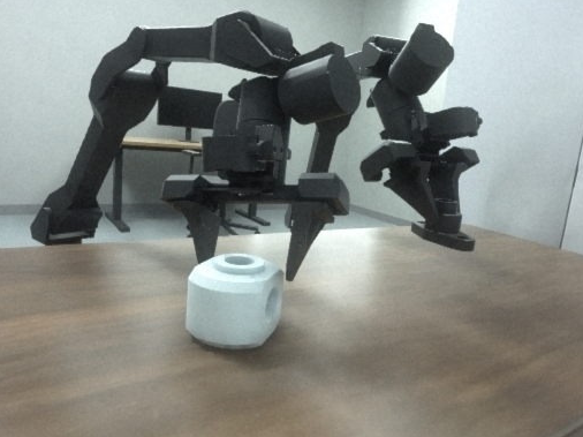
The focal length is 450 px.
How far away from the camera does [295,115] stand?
444 mm

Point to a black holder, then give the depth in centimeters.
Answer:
[440, 236], 53.8 centimeters

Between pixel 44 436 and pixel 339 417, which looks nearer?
pixel 44 436

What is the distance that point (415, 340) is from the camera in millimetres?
452

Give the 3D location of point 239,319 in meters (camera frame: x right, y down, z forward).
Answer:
(-0.045, 0.087, 0.393)

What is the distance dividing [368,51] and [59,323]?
494 millimetres

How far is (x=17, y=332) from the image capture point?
404 mm

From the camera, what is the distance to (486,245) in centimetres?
92.7

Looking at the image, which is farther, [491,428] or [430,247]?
[430,247]

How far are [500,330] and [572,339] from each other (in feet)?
0.25

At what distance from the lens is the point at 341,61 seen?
42.8 cm

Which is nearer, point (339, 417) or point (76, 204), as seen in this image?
point (339, 417)

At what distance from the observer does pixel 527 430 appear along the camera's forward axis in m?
0.32

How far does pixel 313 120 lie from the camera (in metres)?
0.45

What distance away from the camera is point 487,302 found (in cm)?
58.1

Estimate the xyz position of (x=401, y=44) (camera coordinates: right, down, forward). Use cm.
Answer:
(15.1, -23.8, 61.3)

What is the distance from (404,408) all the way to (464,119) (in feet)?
1.12

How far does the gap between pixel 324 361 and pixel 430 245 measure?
546mm
